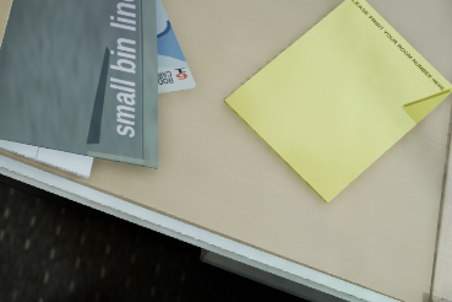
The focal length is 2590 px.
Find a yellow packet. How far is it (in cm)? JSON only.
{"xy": [328, 133], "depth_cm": 166.5}
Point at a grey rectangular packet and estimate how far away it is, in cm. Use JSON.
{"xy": [96, 77], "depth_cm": 161.5}
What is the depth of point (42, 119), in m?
1.584
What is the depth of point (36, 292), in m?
2.354
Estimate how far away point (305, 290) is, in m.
2.238
